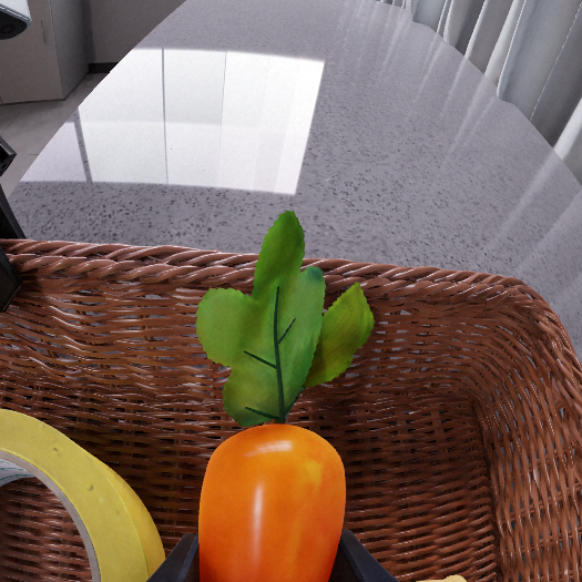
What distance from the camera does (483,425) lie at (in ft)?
0.578

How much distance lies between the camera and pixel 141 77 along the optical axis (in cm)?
37.0

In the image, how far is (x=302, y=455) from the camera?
0.091 meters

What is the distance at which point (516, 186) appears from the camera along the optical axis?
0.369 metres

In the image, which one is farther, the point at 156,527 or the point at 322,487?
the point at 156,527

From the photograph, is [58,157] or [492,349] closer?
[492,349]

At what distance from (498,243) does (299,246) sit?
0.262 m

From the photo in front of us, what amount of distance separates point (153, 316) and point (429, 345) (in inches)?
5.68

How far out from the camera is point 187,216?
0.811 feet

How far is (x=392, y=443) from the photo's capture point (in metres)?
0.167

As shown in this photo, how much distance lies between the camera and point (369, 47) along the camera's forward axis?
0.579m

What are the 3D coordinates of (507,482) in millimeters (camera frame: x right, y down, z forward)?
(110, 95, 153)

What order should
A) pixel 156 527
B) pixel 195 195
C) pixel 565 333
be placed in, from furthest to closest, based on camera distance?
1. pixel 195 195
2. pixel 565 333
3. pixel 156 527

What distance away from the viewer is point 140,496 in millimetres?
133

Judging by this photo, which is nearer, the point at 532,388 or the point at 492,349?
the point at 532,388

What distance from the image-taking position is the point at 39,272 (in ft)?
0.412

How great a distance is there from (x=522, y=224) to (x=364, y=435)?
284 mm

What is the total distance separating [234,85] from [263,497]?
41.2 cm

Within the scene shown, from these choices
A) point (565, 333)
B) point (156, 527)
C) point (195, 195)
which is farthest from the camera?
point (195, 195)

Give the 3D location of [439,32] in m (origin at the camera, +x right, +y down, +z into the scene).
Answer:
(0.442, -0.725, 0.855)

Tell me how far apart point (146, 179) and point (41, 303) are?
15.8 cm

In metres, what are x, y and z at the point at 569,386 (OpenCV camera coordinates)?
(0.132, 0.045, 0.142)

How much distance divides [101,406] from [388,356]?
133mm
